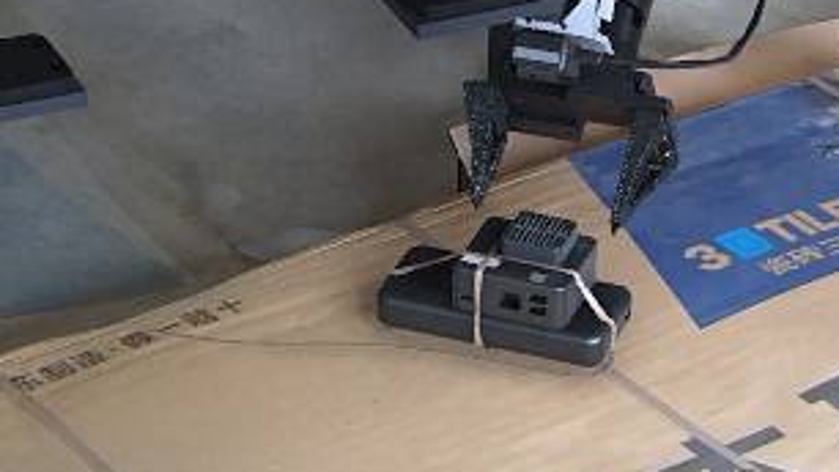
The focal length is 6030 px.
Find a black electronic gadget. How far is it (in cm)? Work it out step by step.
Pixel: (508, 286)
Edges: (400, 260), (629, 302)
Apparent span = √((629 - 400)² + (302 - 260)²) = 233 px
Actual span ≈ 15.6 cm
Depth = focal length × actual span / apparent span = 6030 × 15.6 / 233 = 403.7 cm
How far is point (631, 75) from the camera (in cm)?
396.5
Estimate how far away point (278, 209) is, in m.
4.263
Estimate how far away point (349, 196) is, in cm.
428.3
